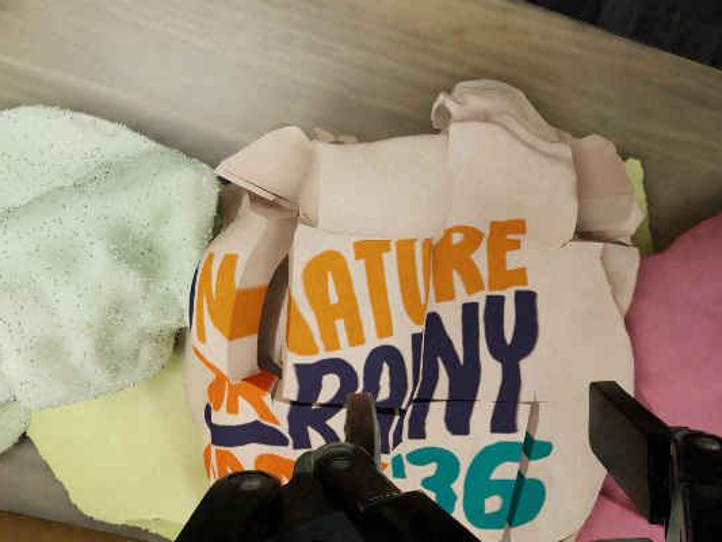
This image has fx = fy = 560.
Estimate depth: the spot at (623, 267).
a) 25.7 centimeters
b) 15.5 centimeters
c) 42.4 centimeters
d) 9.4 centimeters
a

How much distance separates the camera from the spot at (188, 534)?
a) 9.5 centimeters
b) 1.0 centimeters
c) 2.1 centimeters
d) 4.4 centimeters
a

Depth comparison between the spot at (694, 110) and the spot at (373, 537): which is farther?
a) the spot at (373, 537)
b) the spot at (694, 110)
b

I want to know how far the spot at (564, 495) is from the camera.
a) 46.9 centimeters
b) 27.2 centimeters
b

